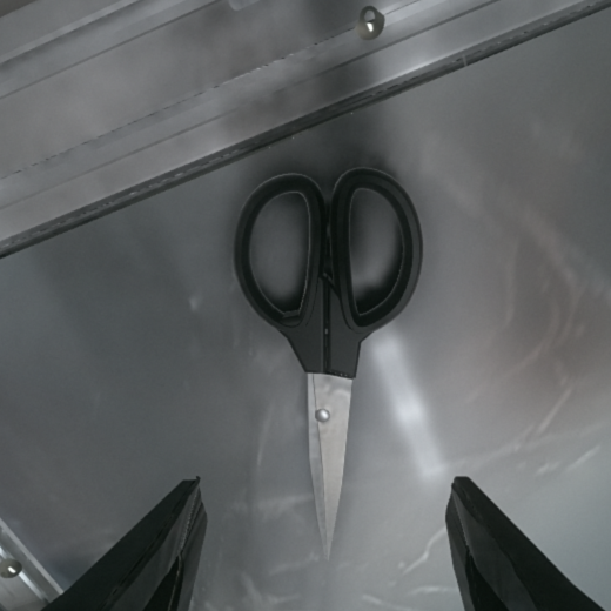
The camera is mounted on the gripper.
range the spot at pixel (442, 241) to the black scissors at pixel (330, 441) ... 3.7 inches
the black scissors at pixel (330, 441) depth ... 6.1 inches
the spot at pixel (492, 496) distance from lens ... 6.7 inches
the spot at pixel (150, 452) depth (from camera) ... 6.7 inches
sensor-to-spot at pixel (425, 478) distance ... 6.6 inches
